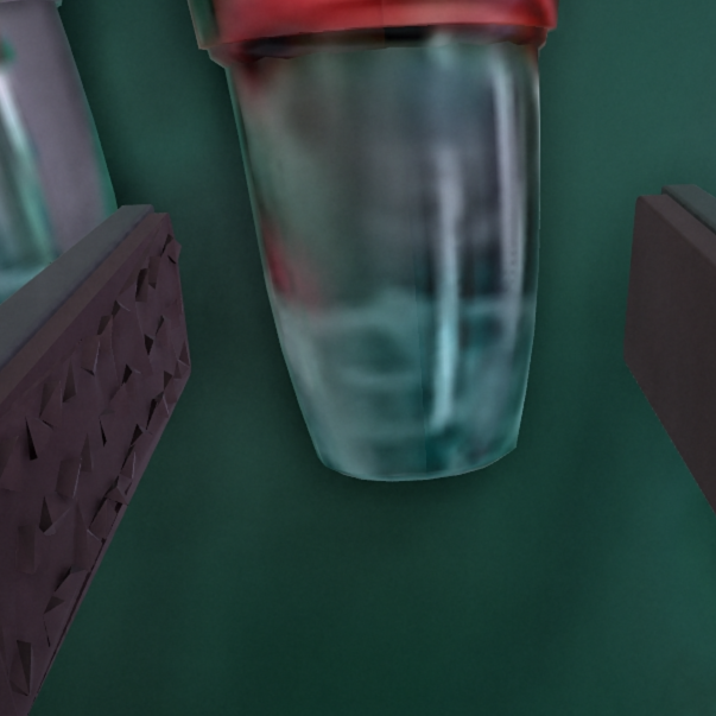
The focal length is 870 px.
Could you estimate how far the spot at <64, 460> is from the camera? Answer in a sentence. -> From the look of it, the spot at <64, 460> is 0.063 meters from the camera.
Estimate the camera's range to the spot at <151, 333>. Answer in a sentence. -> The range from the camera to the spot at <151, 333> is 0.086 meters.
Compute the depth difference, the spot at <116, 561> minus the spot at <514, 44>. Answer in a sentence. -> In this image, the spot at <116, 561> is behind the spot at <514, 44> by roughly 0.035 meters.
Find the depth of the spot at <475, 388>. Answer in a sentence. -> From the lens, the spot at <475, 388> is about 0.103 meters away.
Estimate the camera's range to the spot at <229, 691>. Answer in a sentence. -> The spot at <229, 691> appears at a camera distance of 0.135 meters.
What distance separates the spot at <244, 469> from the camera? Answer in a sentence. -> The spot at <244, 469> has a depth from the camera of 0.130 meters.
